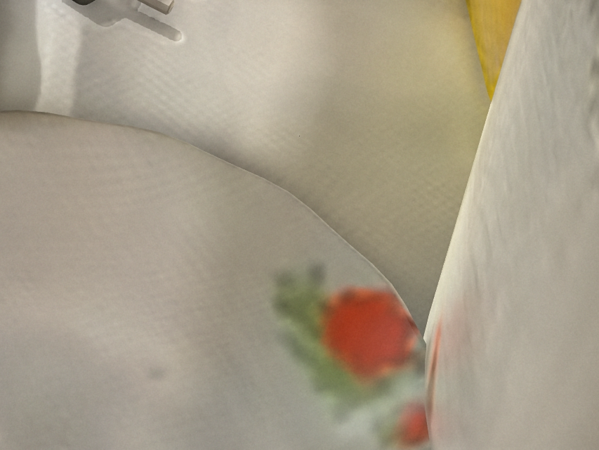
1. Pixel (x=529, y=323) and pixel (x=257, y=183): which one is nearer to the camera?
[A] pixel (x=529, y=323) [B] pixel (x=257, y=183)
[A]
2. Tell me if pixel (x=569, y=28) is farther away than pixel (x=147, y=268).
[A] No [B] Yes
[A]
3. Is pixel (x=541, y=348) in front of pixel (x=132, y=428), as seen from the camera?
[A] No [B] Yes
[B]
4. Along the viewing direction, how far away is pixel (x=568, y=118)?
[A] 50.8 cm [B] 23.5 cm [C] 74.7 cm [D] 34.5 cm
[D]
